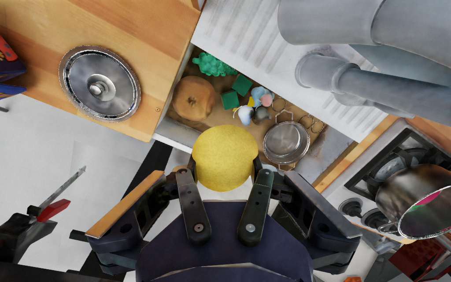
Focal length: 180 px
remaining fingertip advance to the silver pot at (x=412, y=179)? About 6.2 cm, forward only.
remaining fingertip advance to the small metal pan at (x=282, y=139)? About 20.2 cm, forward only.
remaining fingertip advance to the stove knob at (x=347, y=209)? About 10.4 cm, forward only.
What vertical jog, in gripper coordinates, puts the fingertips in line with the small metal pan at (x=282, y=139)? Move 7.3 cm down.
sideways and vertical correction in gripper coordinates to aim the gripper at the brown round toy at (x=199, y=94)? Shift 4.2 cm left and 4.1 cm up.
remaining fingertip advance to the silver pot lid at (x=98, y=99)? About 8.2 cm, forward only.
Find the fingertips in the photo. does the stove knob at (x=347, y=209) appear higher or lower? The stove knob at (x=347, y=209) is lower in the photo.
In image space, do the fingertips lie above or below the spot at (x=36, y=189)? In the image, the fingertips are above the spot at (x=36, y=189).
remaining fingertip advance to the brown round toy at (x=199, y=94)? About 13.5 cm, forward only.
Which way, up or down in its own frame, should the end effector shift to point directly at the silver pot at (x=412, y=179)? Shift down.
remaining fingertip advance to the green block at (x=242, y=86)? About 17.5 cm, forward only.
